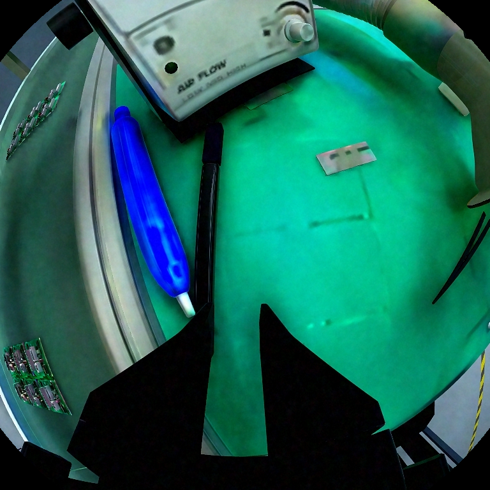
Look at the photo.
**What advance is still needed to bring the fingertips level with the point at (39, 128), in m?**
0.20 m

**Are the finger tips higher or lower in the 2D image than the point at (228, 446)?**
Higher

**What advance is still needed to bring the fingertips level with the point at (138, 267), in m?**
0.03 m

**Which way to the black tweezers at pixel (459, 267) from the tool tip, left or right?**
Right

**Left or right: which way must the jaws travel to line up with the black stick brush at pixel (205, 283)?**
Left

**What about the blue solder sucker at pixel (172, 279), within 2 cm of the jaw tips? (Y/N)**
N

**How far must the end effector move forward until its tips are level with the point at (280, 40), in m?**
0.08 m

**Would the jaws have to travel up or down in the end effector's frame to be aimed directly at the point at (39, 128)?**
Up

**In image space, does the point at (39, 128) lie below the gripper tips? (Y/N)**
N

